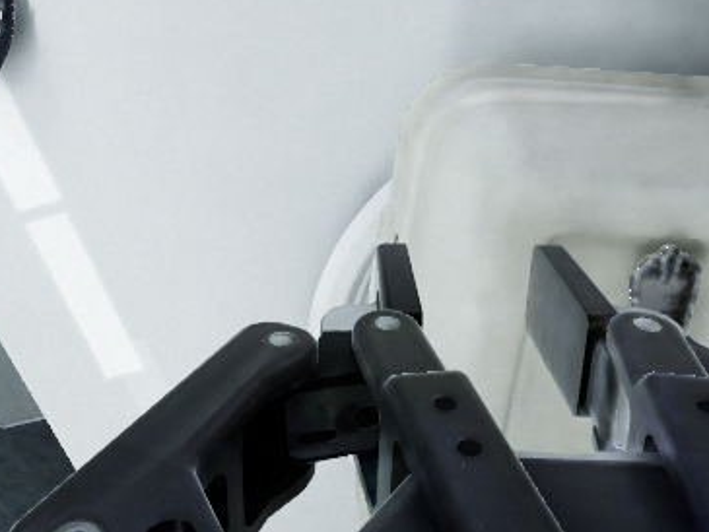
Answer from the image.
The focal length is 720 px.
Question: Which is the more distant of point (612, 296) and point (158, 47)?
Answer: Point (158, 47) sits farther back.

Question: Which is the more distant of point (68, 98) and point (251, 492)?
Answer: Point (68, 98) sits farther back.

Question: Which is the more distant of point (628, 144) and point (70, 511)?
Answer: Point (628, 144) sits farther back.

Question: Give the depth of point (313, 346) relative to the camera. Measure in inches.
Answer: Around 4.7 inches.

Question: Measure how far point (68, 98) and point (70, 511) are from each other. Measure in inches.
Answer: Straight line: 8.8 inches.

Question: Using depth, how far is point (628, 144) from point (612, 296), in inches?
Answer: Estimated: 1.7 inches.

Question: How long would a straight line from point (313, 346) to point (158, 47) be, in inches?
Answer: My estimate is 7.3 inches.

